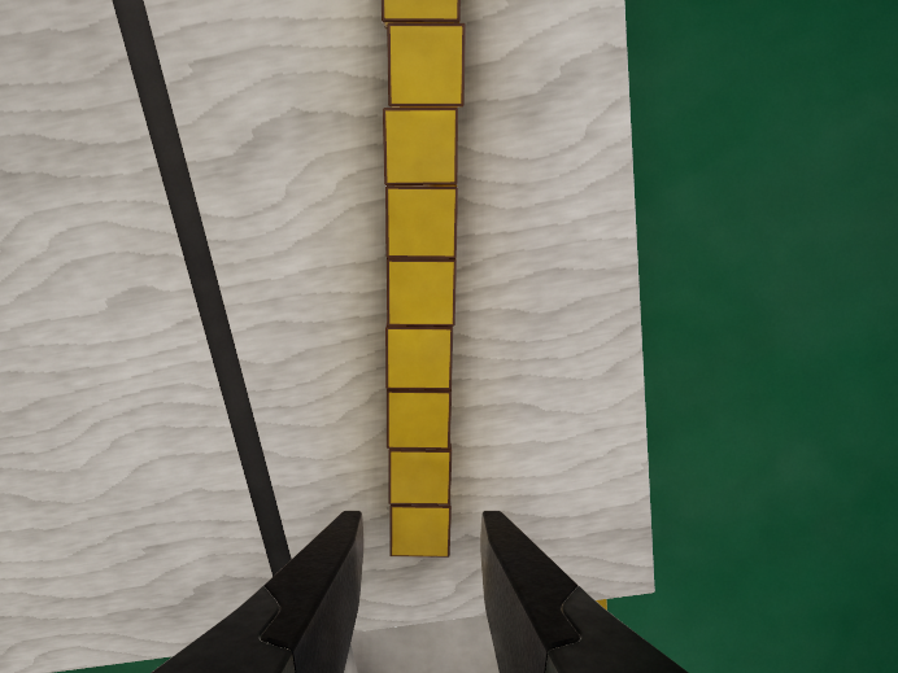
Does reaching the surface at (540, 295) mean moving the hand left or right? right
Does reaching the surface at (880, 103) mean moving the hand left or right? right
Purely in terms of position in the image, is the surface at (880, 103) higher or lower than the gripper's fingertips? Higher.
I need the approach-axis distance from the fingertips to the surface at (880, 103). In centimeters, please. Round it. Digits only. 13
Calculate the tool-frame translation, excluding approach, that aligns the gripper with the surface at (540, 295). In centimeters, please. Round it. right 3, up 4
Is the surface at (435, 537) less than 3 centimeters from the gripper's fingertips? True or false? True.
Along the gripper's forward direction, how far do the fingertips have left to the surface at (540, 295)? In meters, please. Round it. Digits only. 0.03
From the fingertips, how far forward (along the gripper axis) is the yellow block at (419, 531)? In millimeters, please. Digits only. 7
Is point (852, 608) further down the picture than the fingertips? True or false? True.
